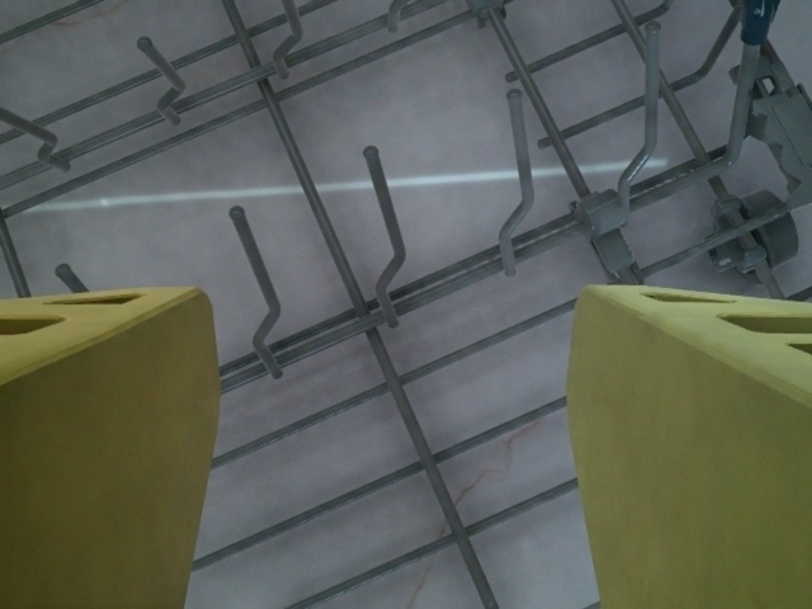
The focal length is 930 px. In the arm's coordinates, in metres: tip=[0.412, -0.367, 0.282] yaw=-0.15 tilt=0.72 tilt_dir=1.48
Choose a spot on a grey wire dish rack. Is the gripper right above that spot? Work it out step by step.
Grey wire dish rack: at (768, 230)
Spot straight below the gripper: (441, 470)
Error right in the picture ≈ 0.115 m
Error up in the picture ≈ 0.081 m
Picture right, in the arm's axes = (cos(yaw), sin(yaw)) = (cos(-0.15), sin(-0.15)) = (0.989, -0.149)
Picture up, in the arm's axes = (-sin(yaw), cos(yaw)) = (0.149, 0.989)
Move = error right × picture right + error up × picture up = 0.115 × (0.989, -0.149) + 0.081 × (0.149, 0.989) = (0.126, 0.063) m
New position = tip + move = (0.412, -0.367) + (0.126, 0.063) = (0.538, -0.304) m
Distance to move = √(0.126² + 0.063²) = 0.141 m
Lined up (within 0.02 m)? 0.141 ≥ 0.02, so no
